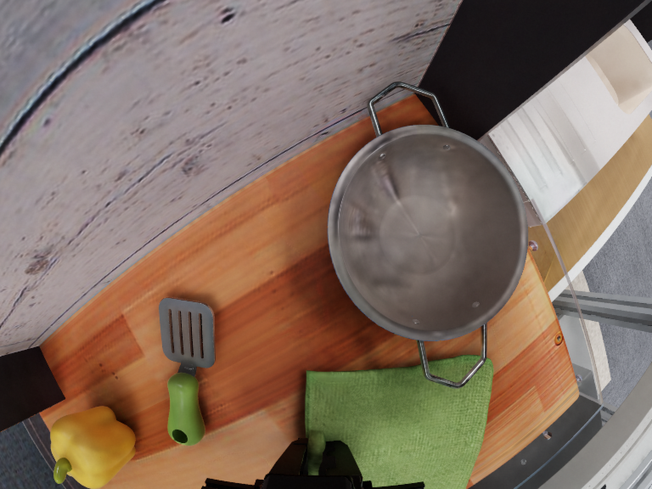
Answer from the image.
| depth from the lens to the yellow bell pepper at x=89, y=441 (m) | 0.102 |
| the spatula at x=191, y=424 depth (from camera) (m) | 0.131 |
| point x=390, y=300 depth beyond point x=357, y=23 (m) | 0.066 |
